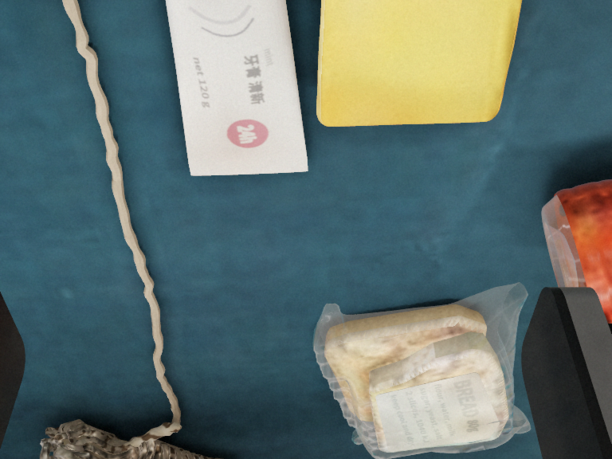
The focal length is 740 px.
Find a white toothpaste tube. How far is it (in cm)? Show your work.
Location: (225, 52)
Endpoints: (179, 93), (296, 77)
Span in the image = √((296 − 179)² + (93 − 77)²) = 118 px
Actual span ≈ 4.7 cm
Depth = focal length × actual span / span in the image = 740 × 4.7 / 118 = 29.5 cm
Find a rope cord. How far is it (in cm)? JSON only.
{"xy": [155, 320], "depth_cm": 40.7}
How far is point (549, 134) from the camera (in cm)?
32.5
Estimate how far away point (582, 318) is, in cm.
10.7
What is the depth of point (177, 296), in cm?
40.0
